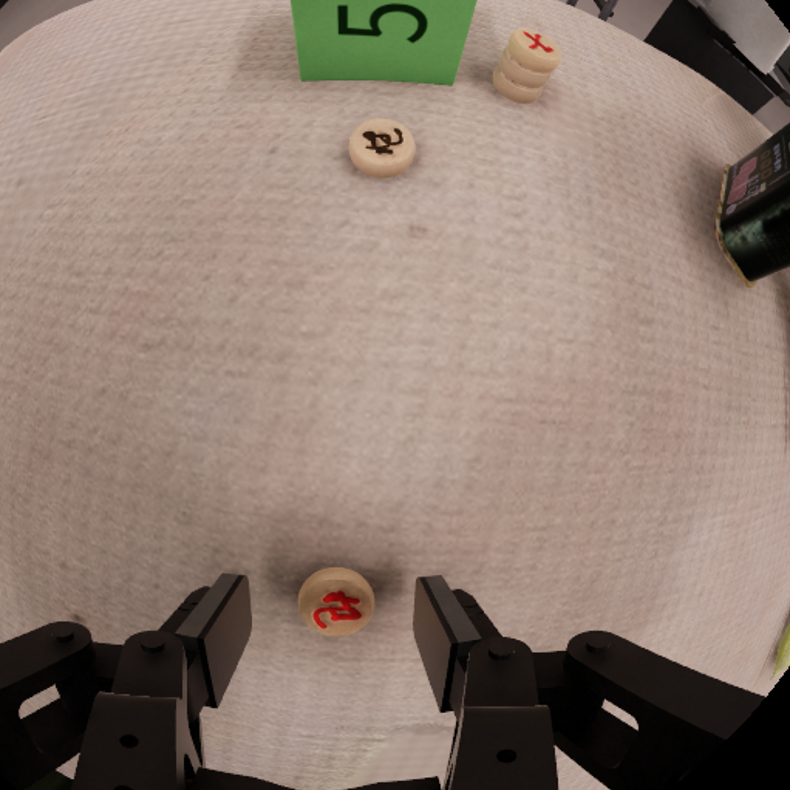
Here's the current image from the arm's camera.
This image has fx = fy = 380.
Prompt: What distance is pixel (325,57) from the robot's fingertips?
Response: It's 19.9 cm.

Prompt: How far the fingers are from pixel (500,78)?
Response: Pixel (500,78) is 21.5 cm away.

Prompt: How far is pixel (364,612) in front of your fingers, counting only the gripper's forward direction?
Response: 1.2 cm from the fingertips.

Prompt: Give the lateral move that would center the gripper on pixel (364,612).
Response: Should be 1.0 cm right.

